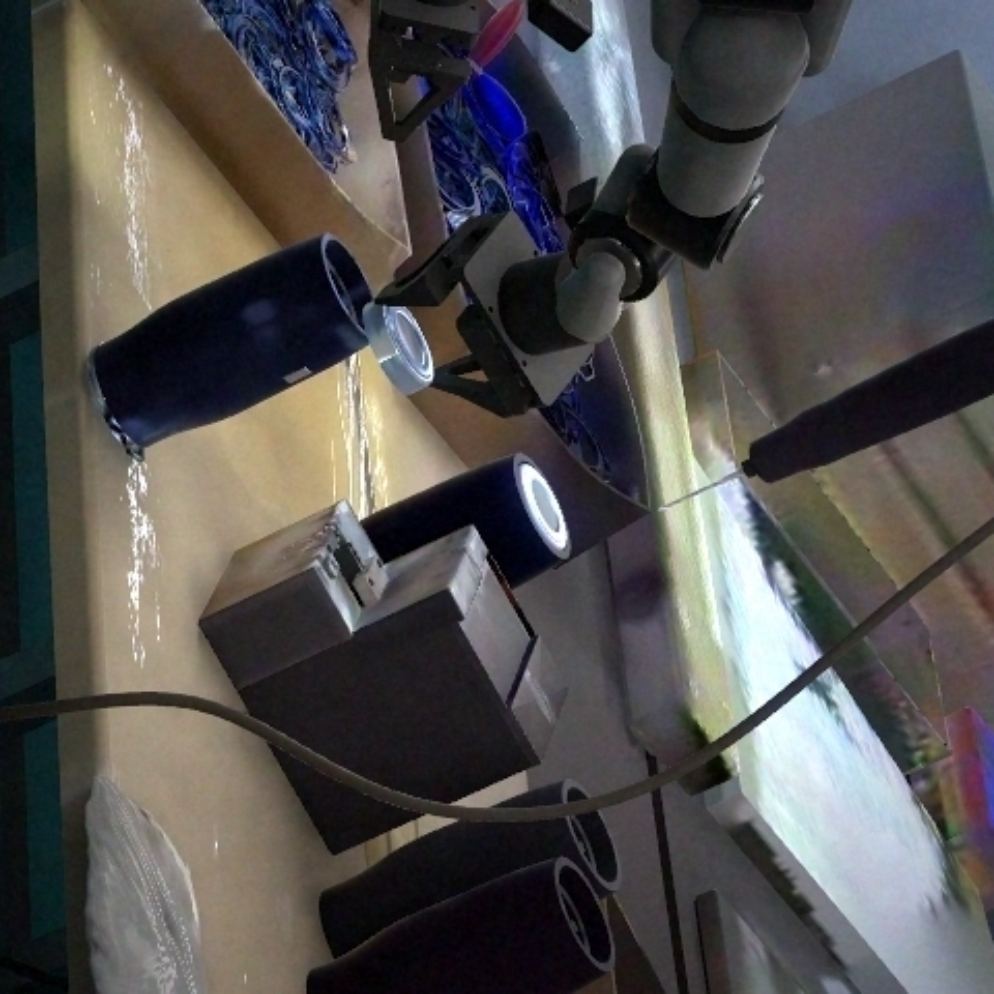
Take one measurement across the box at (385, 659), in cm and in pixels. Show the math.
True size: about 20.6 cm
Opposite edges: (303, 517), (465, 797)
Size in pixels = sqrt((465 - 303)^2 + (797 - 517)^2) = 323 px
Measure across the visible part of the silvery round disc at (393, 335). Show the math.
True size: about 5.6 cm
Opposite edges: (378, 304), (420, 388)
Size in pixels = sqrt((420 - 378)^2 + (388 - 304)^2) = 94 px
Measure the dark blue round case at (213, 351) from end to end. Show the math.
True size: about 18.2 cm
Opposite edges: (99, 409), (366, 276)
Size in pixels = sqrt((366 - 99)^2 + (409 - 276)^2) = 298 px
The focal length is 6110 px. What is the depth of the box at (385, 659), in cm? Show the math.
Depth = focal length * true size / size in pixels = 6110 * 20.6 / 323 = 389.7 cm
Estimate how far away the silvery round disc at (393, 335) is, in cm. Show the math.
Depth = focal length * true size / size in pixels = 6110 * 5.6 / 94 = 364.0 cm
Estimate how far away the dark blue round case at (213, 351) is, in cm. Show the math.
Depth = focal length * true size / size in pixels = 6110 * 18.2 / 298 = 373.2 cm
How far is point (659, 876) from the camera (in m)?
4.375
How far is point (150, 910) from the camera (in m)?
3.415
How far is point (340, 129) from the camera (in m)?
4.315
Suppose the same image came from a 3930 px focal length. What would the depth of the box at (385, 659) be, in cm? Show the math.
Depth = focal length * true size / size in pixels = 3930 * 20.6 / 323 = 250.6 cm
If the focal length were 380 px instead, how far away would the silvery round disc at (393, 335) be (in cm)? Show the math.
Depth = focal length * true size / size in pixels = 380 * 5.6 / 94 = 22.6 cm
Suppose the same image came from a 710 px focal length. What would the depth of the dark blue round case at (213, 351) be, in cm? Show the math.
Depth = focal length * true size / size in pixels = 710 * 18.2 / 298 = 43.4 cm
